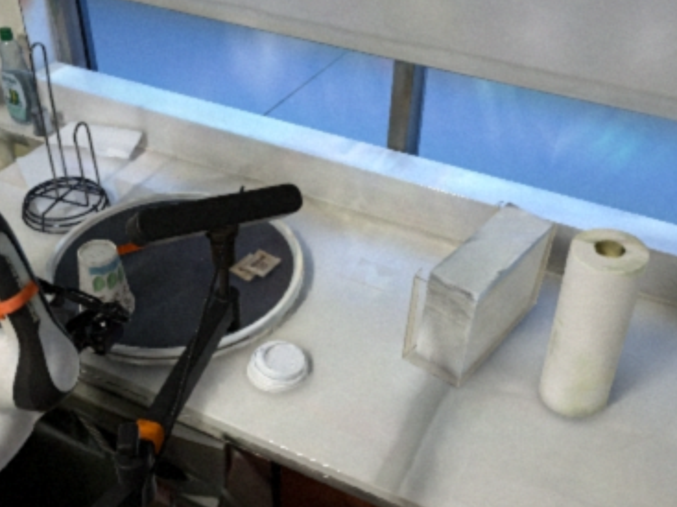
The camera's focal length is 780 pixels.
distance from camera to the kitchen roll seen at (591,281)? Report lengths in m. Format: JSON

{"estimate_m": 1.03}

Which is closer to where the photo was taken from, the clear towel holder seen at (436,343) or the dish soap bottle seen at (13,56)? Format: JSON

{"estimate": "clear towel holder"}

What distance separates the kitchen roll seen at (591,281) from the white cup lid seen at (288,367)? Report lengths in m. Format: JSON

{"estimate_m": 0.47}

Give me the range from the camera to the white cup lid seen at (288,367). Report lengths in m. Format: JSON

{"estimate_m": 1.21}

Is point (281,259) further away from the camera than point (517,472)? Format: JSON

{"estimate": true}

Determine the distance from point (434,404) to the dish soap bottle seen at (13,56). Report lengths in m. Format: JSON

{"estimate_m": 1.21}

